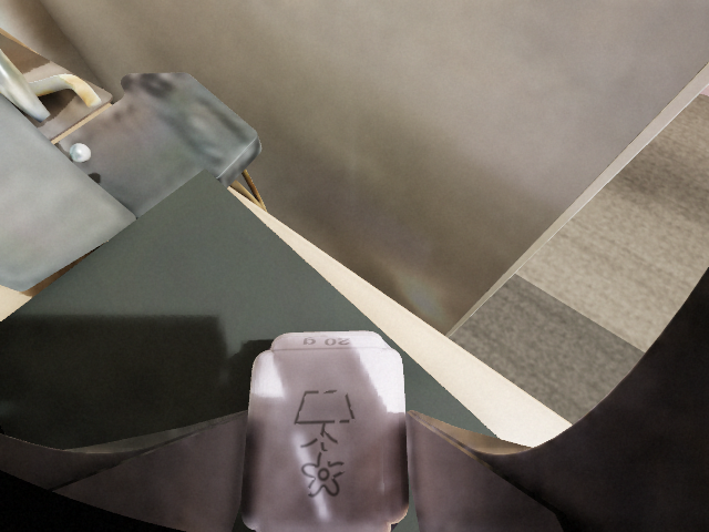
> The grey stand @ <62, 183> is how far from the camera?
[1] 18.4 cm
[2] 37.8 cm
[1]
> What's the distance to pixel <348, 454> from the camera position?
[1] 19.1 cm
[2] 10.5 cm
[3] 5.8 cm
[2]
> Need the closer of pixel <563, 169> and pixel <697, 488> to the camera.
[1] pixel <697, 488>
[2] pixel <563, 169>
[1]
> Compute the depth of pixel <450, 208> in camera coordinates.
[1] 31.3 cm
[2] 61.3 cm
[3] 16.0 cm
[1]
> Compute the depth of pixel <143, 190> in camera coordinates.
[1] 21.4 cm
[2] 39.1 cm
[1]
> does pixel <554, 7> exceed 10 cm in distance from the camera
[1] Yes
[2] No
[1]
